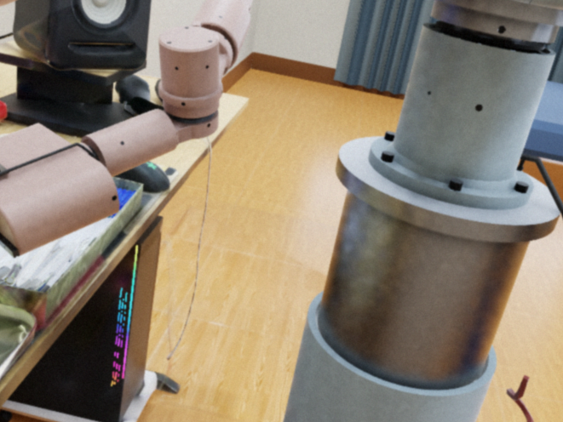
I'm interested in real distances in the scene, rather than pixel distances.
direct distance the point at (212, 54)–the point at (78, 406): 107.6 cm
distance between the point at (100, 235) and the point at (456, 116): 44.7 cm
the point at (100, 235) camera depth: 75.4 cm
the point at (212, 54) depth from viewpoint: 64.1 cm
